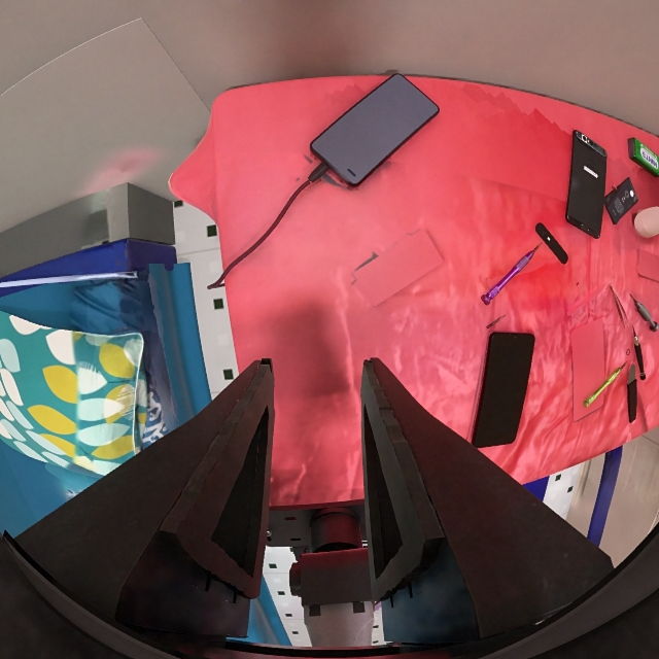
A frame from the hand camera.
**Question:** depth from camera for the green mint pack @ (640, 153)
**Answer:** 32 cm

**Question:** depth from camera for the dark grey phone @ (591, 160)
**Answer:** 34 cm

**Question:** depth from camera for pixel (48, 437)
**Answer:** 54 cm

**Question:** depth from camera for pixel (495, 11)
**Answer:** 19 cm

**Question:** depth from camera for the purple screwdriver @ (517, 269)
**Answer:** 37 cm

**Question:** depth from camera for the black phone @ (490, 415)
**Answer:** 39 cm

